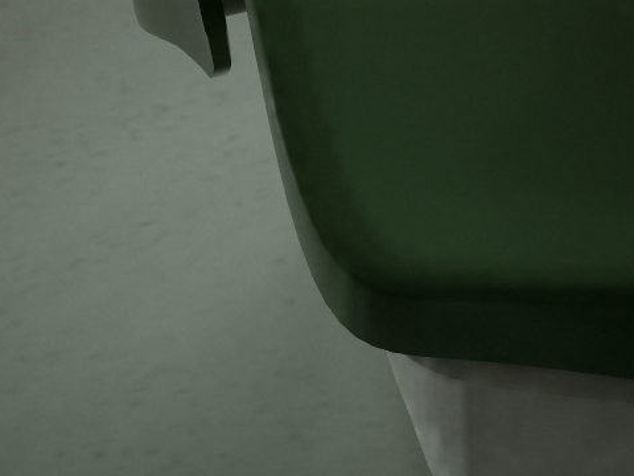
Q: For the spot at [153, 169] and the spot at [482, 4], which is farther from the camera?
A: spot at [153, 169]
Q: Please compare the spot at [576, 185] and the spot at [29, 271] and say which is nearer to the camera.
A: spot at [576, 185]
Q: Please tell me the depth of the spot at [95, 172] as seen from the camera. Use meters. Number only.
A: 0.568
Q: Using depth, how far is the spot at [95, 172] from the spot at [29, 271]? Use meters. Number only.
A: 0.031
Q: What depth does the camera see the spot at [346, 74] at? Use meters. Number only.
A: 0.321
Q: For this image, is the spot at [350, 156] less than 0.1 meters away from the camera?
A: no
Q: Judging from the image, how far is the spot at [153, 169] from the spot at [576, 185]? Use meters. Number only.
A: 0.263
